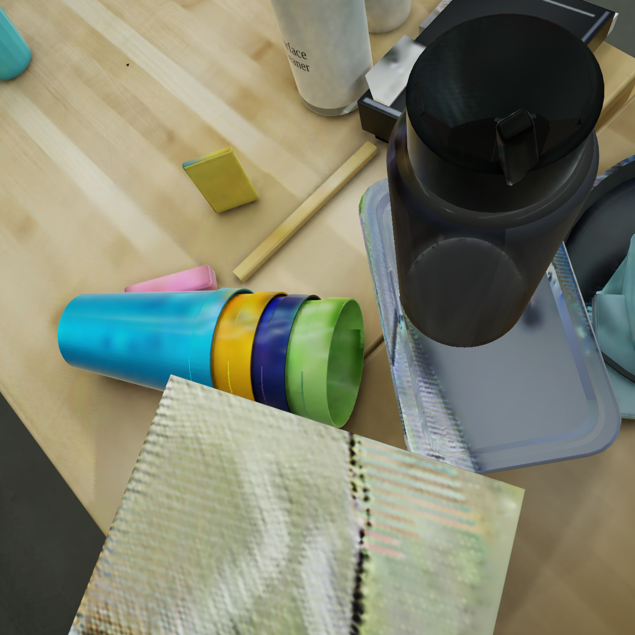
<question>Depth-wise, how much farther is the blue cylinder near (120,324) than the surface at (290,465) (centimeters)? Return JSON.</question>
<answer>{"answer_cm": 19.5}</answer>
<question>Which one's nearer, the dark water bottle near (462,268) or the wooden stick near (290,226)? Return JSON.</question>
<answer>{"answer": "dark water bottle"}</answer>
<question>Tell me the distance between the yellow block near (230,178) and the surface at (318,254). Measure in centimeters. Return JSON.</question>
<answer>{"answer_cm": 9.8}</answer>
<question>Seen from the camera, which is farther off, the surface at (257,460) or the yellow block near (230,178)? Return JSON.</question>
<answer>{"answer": "yellow block near (230,178)"}</answer>
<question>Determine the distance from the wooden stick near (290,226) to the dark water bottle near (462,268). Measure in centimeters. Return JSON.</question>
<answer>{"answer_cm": 26.7}</answer>
